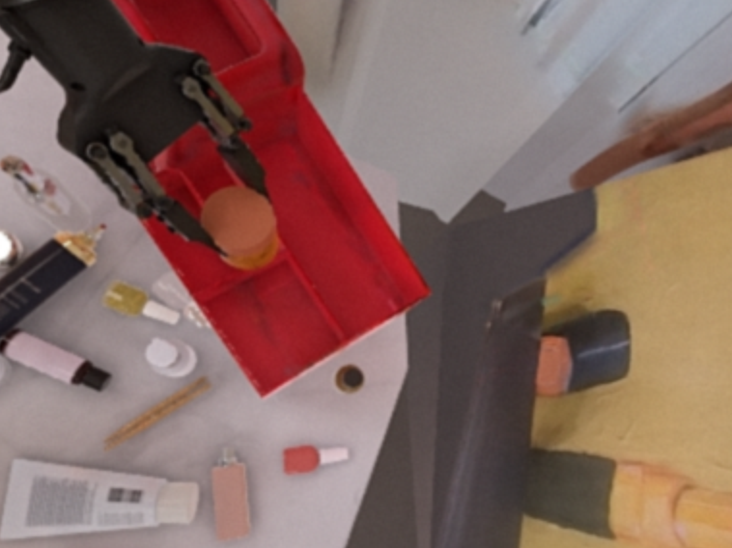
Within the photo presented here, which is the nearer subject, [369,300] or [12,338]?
[369,300]

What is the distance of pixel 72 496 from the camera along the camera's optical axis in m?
0.612

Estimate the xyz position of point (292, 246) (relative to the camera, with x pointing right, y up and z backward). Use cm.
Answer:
(-7.0, 2.2, -57.8)

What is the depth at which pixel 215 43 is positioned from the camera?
0.544 meters

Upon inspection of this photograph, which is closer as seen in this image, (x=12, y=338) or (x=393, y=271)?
(x=393, y=271)

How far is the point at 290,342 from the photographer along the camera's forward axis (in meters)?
0.556

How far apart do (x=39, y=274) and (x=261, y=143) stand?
0.267m

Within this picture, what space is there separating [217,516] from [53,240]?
337 mm

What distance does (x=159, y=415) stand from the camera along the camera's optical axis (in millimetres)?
658

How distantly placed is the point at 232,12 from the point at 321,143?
12.0 cm

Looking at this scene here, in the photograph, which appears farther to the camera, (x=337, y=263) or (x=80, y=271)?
(x=80, y=271)

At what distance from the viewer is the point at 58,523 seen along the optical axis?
60.9 centimetres

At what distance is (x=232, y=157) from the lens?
41.0cm

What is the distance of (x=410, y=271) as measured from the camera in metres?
0.515

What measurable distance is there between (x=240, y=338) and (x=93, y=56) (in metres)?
0.283

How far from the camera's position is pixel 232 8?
513 millimetres

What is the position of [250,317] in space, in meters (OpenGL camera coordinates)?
(-0.107, -0.047, -0.556)

